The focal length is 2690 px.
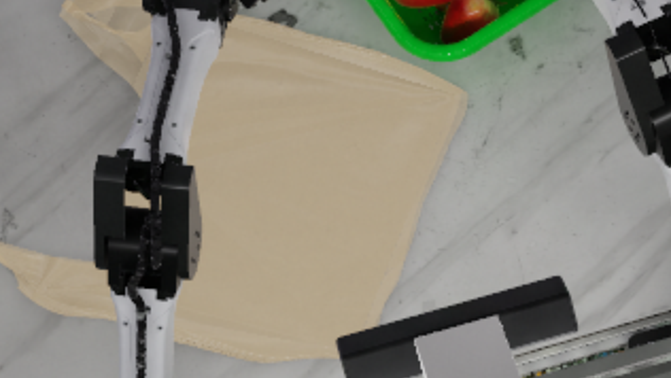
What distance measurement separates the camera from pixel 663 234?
281.6 cm

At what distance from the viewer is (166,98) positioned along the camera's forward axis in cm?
249.4

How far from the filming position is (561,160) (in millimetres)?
2850

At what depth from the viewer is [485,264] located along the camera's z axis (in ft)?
9.253

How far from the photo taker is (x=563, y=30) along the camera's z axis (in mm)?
2894

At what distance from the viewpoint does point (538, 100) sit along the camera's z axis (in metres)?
2.872

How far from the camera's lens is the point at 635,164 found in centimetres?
284.2

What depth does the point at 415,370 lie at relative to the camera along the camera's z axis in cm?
185.9

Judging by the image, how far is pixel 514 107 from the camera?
287.2cm
